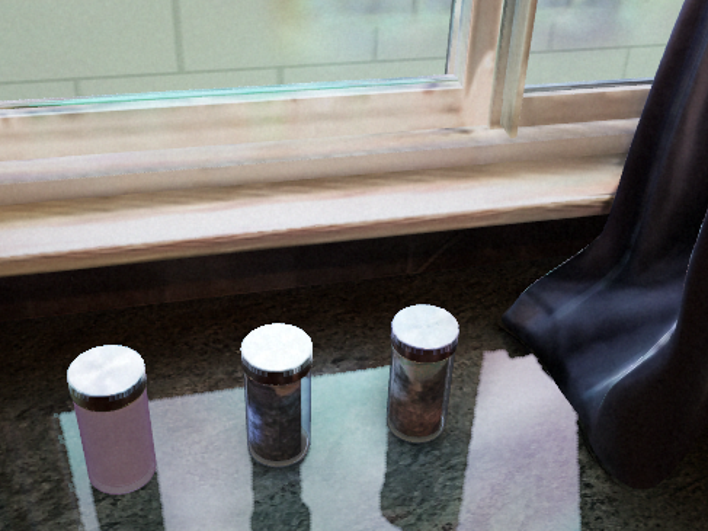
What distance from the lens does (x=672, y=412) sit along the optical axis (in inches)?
25.13

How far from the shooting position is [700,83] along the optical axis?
706mm

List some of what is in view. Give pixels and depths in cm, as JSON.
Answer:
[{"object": "spice jar", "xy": [288, 373], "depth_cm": 60.0}]

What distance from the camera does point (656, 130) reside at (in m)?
0.752

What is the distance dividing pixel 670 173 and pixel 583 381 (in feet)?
0.587

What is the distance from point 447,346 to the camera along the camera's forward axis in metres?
0.621

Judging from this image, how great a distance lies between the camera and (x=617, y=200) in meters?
0.775

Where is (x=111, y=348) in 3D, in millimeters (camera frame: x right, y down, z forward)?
(-149, 51, 610)

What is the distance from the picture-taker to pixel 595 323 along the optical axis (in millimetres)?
731

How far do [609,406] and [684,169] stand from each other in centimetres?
21.7

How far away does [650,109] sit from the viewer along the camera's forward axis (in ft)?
2.451

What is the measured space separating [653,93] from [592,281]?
0.513 feet

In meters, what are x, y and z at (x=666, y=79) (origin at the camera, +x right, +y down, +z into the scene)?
(0.244, -0.145, 0.737)

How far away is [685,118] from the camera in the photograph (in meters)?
0.720
